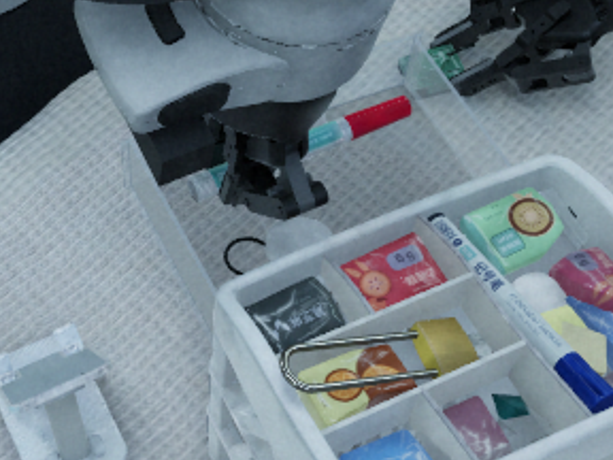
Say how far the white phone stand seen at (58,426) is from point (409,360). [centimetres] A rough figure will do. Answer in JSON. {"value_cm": 24}
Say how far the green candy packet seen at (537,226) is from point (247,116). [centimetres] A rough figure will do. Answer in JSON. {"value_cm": 19}
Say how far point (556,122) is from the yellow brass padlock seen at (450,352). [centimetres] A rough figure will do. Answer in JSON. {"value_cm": 41}
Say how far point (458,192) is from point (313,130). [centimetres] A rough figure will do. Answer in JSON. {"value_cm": 10}
